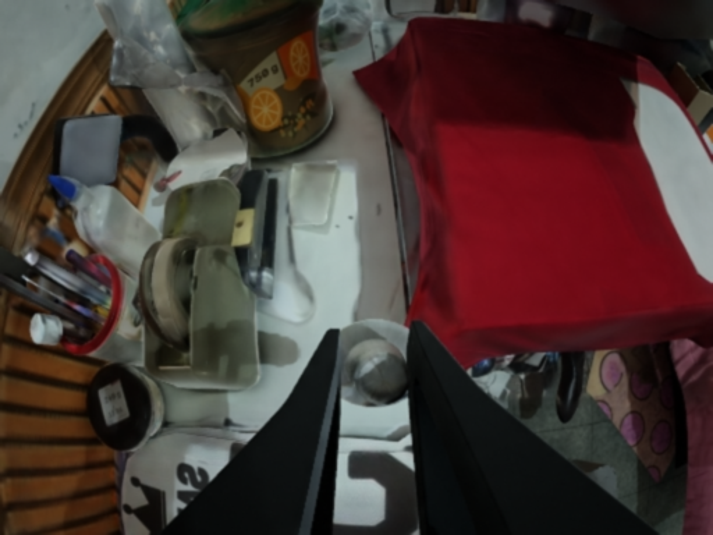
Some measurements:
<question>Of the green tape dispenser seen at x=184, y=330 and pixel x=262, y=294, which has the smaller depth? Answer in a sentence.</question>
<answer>The green tape dispenser seen at x=184, y=330 is nearer.</answer>
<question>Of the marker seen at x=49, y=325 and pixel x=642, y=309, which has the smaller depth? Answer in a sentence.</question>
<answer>The marker seen at x=49, y=325 is nearer.</answer>
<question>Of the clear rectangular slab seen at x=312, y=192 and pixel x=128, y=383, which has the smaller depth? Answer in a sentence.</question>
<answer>Pixel x=128, y=383 is nearer.</answer>
